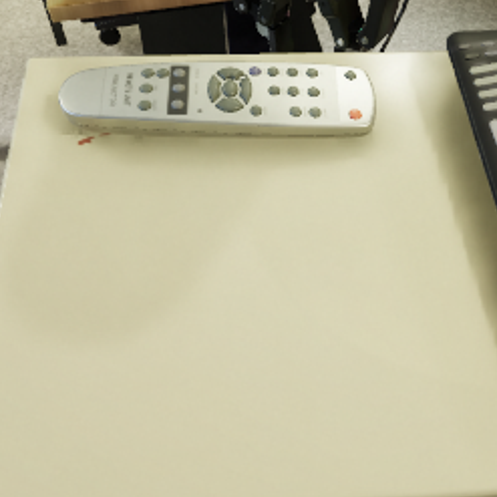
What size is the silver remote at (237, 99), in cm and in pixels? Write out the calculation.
Real span ≈ 16.7 cm
Opposite edges: (58, 99), (376, 99)
Apparent span = 376 − 58 = 318 px
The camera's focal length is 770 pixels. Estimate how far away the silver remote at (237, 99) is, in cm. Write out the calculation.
Distance = focal length × real span ÷ apparent span = 770 × 16.7 ÷ 318 = 40.4 cm
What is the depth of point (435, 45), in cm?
214.4
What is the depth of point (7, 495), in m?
0.300
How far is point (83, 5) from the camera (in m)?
1.110
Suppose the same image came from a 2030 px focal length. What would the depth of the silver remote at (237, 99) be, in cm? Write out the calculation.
Distance = focal length × real span ÷ apparent span = 2030 × 16.7 ÷ 318 = 106.6 cm
